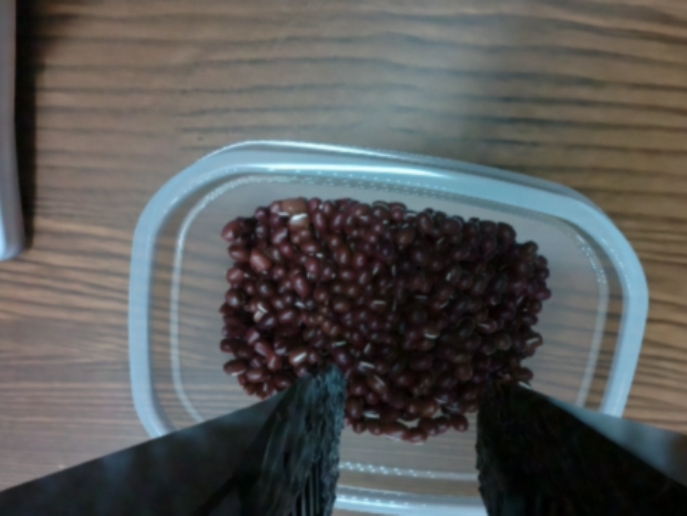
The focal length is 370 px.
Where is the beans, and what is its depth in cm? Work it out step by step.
Location: (349, 218)
Opposite edges: (342, 215), (386, 206)
Apparent size = √((386 − 342)² + (215 − 206)²) = 45 px
True size ≈ 1.7 cm
Distance = focal length × true size ÷ apparent size = 370 × 1.7 ÷ 45 = 14.0 cm
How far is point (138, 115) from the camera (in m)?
0.17
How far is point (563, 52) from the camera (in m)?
0.17
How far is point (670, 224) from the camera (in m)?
0.18
